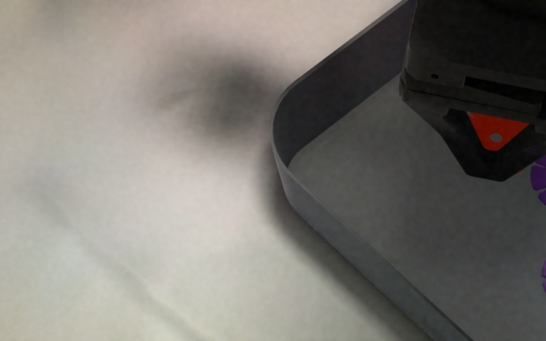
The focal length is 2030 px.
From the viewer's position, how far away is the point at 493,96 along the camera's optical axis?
0.647 meters

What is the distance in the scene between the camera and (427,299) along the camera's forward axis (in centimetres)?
66.9

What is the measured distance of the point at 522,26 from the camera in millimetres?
635

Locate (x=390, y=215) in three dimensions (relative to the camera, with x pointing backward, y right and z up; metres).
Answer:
(-0.725, 0.042, -0.016)

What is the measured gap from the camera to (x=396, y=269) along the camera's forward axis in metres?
0.713

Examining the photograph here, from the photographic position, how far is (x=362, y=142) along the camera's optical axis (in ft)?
2.433

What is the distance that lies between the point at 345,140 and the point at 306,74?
3.7 cm

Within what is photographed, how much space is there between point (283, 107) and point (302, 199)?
3.4 cm

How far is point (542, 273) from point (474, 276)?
2.4cm

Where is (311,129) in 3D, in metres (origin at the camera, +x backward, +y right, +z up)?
(-0.735, 0.014, 0.015)

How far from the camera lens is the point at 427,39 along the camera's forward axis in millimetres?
631

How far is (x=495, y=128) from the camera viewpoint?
0.744 m

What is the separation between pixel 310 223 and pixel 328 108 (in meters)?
0.045

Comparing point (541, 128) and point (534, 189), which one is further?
point (534, 189)

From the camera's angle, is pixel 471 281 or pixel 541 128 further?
pixel 471 281

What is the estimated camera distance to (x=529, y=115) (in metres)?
0.650

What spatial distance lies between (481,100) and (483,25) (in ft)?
0.091

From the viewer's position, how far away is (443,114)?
66.7 centimetres

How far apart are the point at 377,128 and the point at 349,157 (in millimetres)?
17

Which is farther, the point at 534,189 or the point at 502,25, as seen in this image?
the point at 534,189

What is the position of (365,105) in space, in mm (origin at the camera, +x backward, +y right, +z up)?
(-749, 34, 24)
